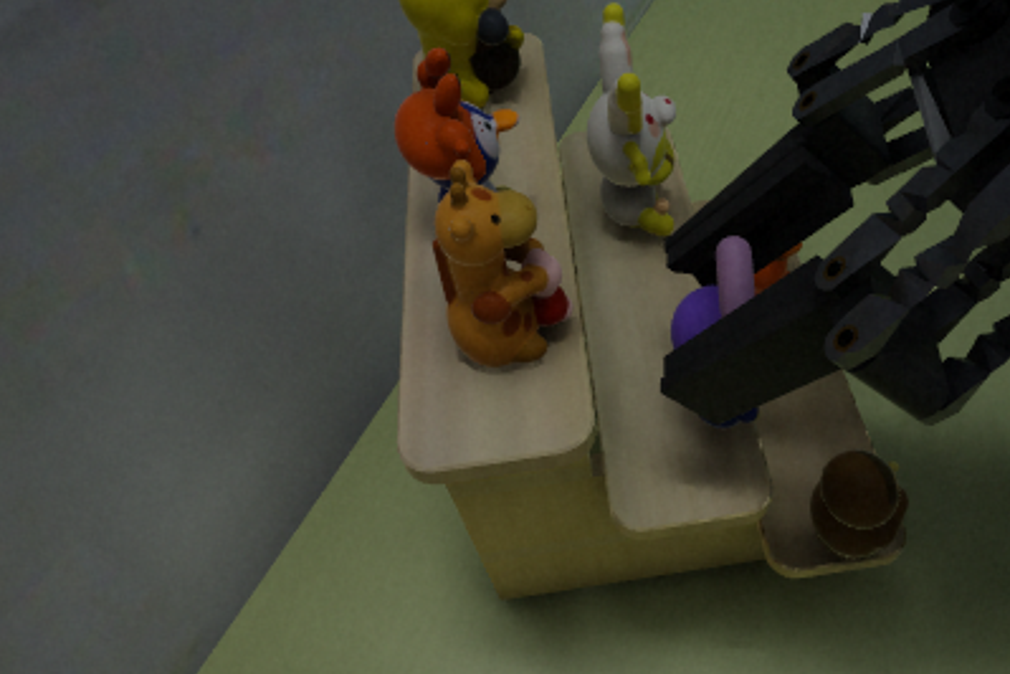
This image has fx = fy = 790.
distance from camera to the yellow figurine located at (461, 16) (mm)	265
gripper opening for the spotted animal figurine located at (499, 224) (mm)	28
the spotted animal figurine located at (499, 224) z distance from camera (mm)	187
